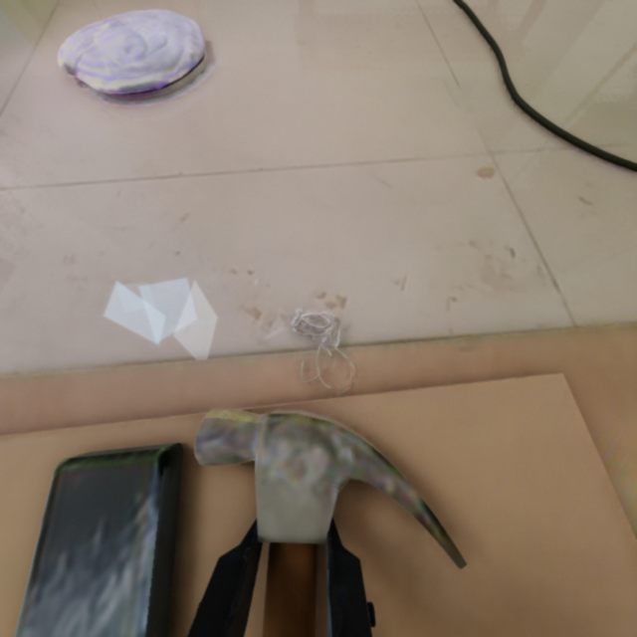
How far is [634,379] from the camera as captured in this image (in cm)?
16.8

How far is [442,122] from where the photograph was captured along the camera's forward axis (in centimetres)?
27.8

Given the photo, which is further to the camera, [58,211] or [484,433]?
[58,211]

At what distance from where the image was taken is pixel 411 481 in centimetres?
13.1

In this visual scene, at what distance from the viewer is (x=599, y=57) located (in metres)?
0.32

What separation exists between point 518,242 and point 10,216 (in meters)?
0.52

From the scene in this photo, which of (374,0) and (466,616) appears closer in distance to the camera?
(466,616)

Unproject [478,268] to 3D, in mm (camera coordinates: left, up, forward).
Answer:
(-154, 48, 212)

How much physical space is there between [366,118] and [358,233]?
0.18m

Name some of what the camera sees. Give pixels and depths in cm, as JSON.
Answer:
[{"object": "dark rectangular block", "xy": [114, 576], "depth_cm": 10.2}, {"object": "cable", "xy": [561, 134], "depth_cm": 26.6}]

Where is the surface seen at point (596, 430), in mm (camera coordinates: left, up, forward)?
(-198, -80, 157)

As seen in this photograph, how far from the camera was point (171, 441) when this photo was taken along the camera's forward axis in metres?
0.14

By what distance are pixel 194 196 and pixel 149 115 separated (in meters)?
0.15

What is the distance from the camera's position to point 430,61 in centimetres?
32.0

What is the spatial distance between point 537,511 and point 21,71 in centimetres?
73.1

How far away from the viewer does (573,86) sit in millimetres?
303

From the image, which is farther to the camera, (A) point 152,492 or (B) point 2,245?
(B) point 2,245

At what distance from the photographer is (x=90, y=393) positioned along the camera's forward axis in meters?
0.16
